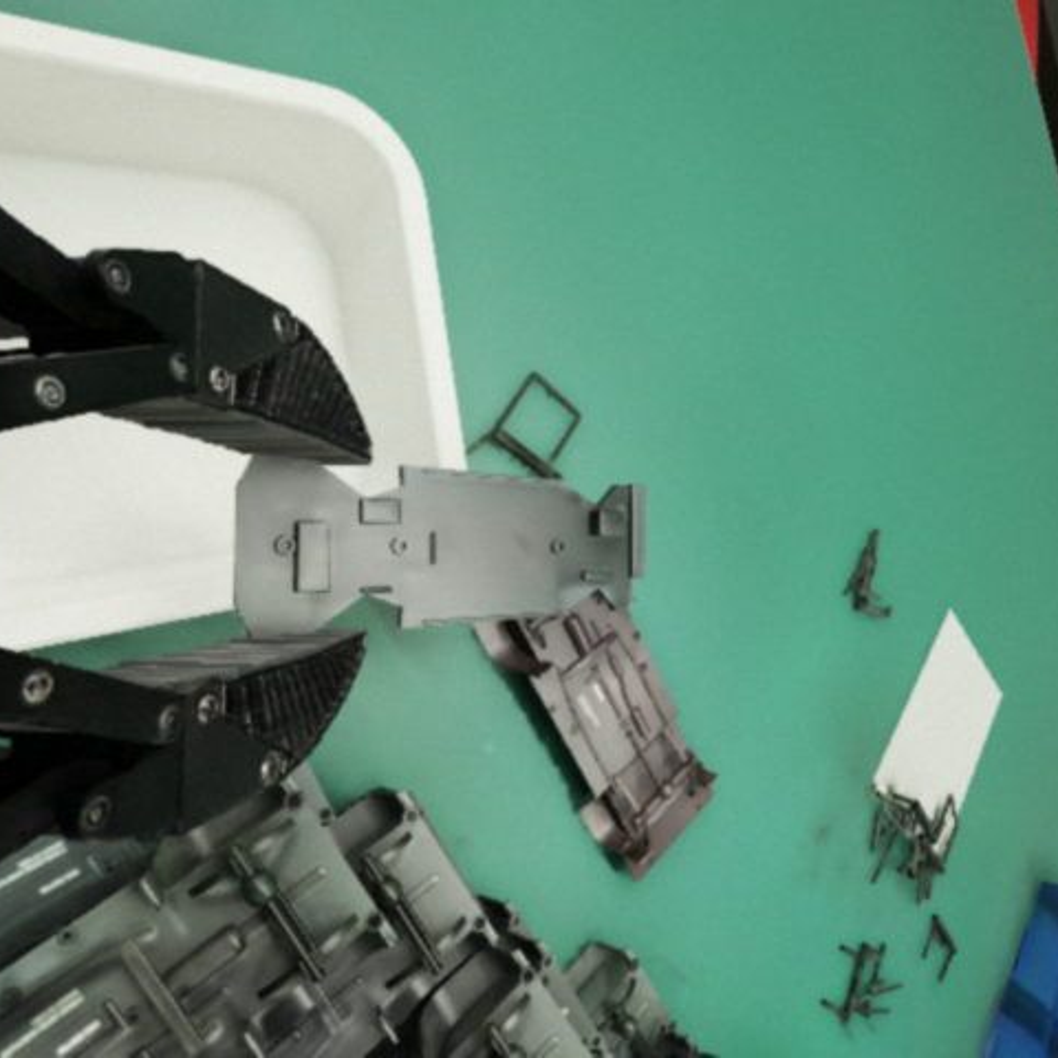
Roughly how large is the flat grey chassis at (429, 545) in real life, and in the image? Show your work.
Physical size ≈ 13.0 cm
Edges: (234, 545), (645, 545)
Size in the image = 645 - 234 = 411 px
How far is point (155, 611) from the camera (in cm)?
21.7
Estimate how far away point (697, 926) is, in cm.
43.0
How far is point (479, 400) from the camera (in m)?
0.348
